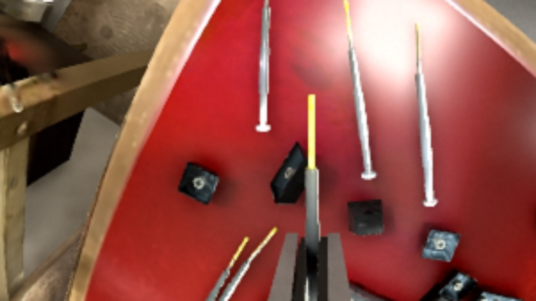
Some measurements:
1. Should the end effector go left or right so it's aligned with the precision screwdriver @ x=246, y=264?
Left
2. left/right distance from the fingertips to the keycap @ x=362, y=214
Right: 0.9 in
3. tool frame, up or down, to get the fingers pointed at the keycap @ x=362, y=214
Down
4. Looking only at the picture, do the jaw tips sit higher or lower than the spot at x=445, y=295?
Higher
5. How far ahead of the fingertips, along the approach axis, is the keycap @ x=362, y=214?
~2.2 in
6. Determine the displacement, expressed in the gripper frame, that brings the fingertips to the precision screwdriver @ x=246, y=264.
Left: 1.6 in; down: 2.1 in; forward: 2.4 in
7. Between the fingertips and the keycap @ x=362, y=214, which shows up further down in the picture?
The fingertips
